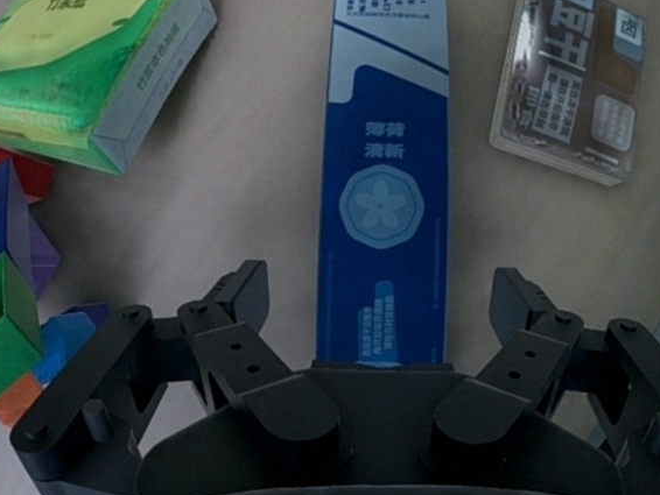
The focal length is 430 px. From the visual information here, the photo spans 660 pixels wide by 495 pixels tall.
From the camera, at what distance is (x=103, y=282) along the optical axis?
232 mm

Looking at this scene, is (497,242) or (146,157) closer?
(497,242)

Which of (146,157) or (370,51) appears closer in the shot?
(370,51)

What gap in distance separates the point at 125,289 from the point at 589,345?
0.231 metres

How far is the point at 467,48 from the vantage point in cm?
21.6

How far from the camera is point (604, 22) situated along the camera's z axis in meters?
0.185

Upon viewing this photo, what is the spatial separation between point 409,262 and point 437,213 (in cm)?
2.3

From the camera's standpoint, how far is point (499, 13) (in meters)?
0.215

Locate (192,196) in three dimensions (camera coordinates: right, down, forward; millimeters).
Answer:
(-77, -28, 228)

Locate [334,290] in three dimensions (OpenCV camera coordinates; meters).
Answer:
(0.002, 0.018, 0.175)

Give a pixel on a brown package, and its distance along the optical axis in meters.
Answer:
(584,129), 0.184 meters

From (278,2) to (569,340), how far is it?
239mm

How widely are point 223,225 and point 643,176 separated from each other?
0.806 ft

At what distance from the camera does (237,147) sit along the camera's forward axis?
0.743 feet

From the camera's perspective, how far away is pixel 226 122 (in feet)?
0.748

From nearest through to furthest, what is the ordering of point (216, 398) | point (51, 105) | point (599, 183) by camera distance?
1. point (216, 398)
2. point (51, 105)
3. point (599, 183)

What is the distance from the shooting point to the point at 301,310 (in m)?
0.219

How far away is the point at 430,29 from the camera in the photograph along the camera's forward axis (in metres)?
0.176
